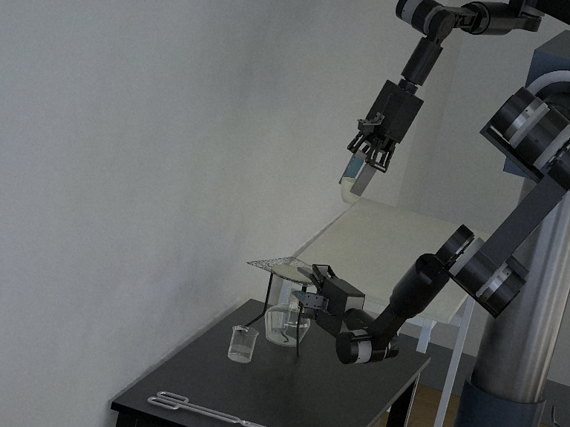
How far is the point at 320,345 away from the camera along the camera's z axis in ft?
15.225

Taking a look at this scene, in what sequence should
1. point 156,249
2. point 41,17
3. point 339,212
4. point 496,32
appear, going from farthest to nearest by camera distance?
point 339,212 > point 496,32 > point 156,249 > point 41,17

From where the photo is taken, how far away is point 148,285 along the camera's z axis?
4.127m

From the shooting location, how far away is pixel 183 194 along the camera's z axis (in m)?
4.180

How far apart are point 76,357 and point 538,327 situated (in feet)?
2.949

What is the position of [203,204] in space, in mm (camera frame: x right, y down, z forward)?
(-154, -18, 4339)

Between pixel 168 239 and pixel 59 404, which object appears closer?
pixel 59 404

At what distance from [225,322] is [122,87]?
109.6 centimetres

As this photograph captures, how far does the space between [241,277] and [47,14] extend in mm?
1679

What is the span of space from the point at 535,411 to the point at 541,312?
0.199 m

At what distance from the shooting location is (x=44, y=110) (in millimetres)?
3310

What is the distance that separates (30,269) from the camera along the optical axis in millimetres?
3461

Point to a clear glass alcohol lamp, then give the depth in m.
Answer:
(277, 318), 4.562 m

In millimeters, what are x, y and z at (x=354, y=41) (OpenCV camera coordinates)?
(158, -393, 5215)

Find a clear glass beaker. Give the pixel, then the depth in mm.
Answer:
[242,353], 4419 mm

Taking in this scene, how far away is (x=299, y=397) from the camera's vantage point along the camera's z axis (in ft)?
14.158

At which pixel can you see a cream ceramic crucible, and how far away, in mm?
[346,193], 4352 mm

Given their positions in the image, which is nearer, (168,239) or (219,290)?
(168,239)

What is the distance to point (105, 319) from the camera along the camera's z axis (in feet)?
12.891

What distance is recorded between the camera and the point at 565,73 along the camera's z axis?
3.966 meters

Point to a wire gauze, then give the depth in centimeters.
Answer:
(286, 271), 456.8 centimeters
